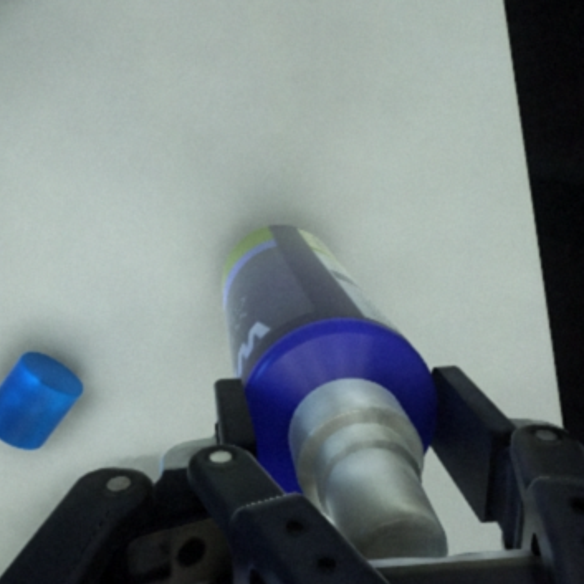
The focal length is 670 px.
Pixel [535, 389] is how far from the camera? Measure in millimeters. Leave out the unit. 345
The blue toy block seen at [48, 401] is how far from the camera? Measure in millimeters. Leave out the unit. 280
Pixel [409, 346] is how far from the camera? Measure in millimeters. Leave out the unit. 164
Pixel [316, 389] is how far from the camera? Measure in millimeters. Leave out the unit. 155
